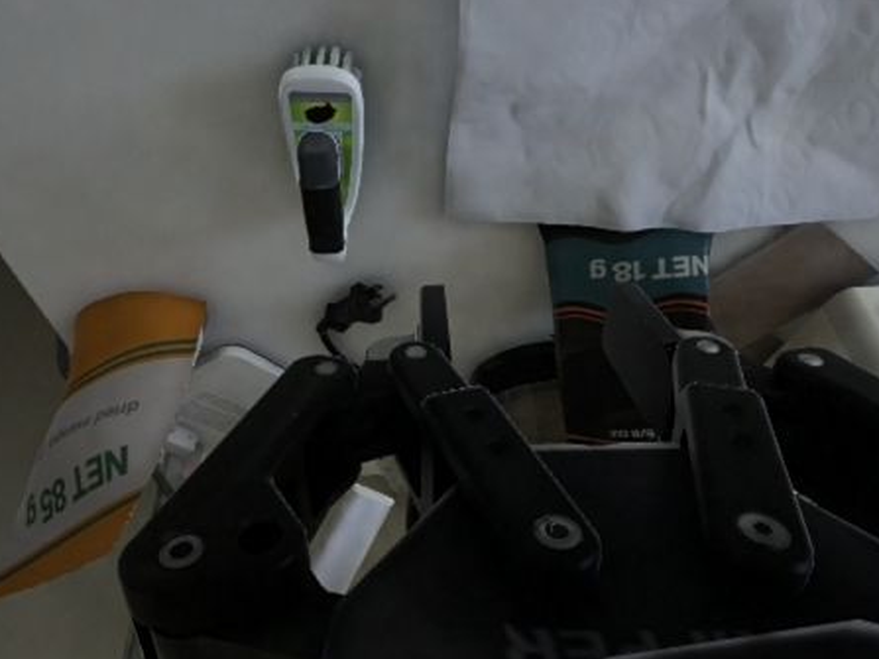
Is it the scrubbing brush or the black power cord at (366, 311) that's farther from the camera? black power cord
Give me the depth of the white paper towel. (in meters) 0.304
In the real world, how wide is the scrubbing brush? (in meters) 0.037
